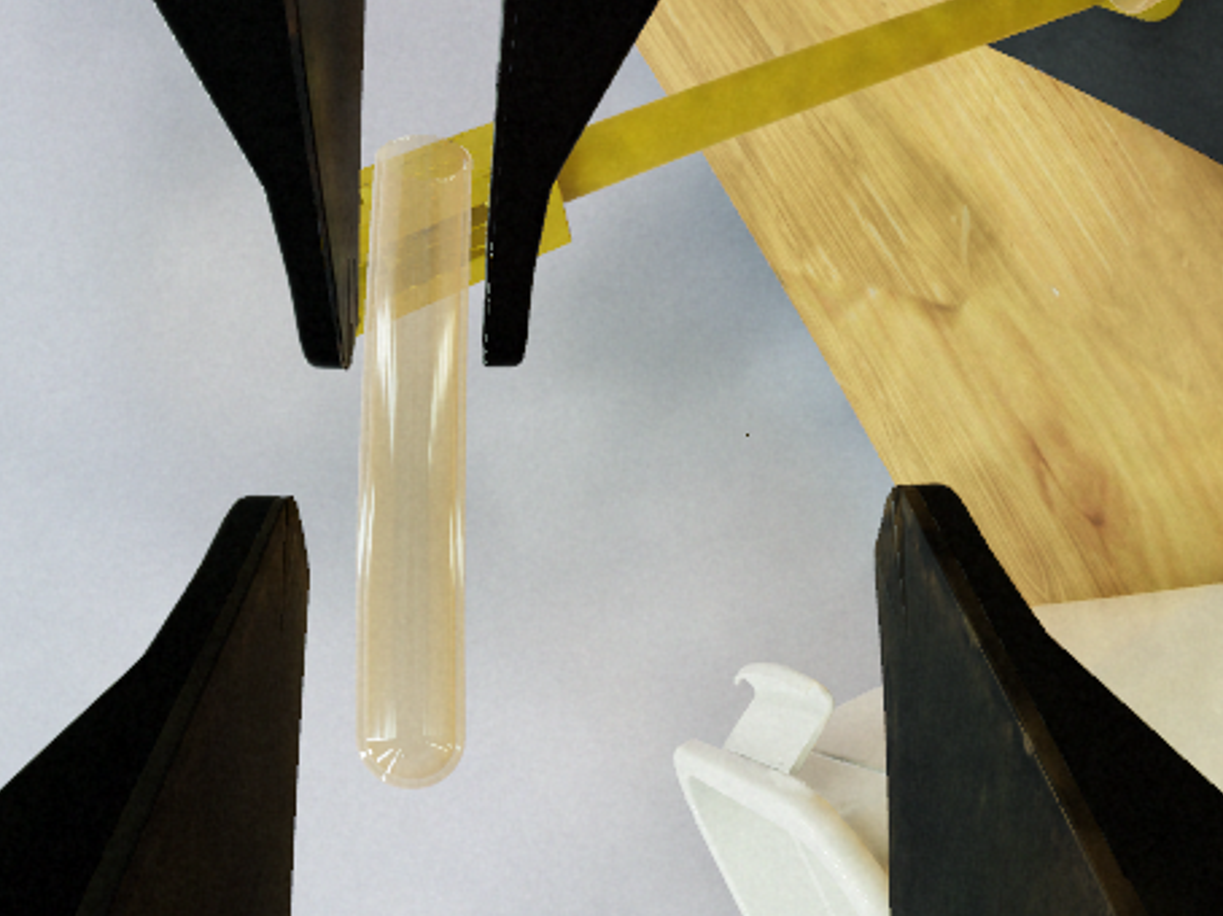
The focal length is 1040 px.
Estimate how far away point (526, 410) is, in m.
0.559
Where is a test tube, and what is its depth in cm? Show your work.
Location: (389, 591)
Endpoints: (358, 461), (465, 462)
Span in the image = √((465 - 358)² + (462 - 461)²) = 107 px
True span ≈ 1.2 cm
Depth = focal length · true span / span in the image = 1040 · 1.2 / 107 = 11.7 cm
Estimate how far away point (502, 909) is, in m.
0.460
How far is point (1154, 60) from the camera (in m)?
0.252
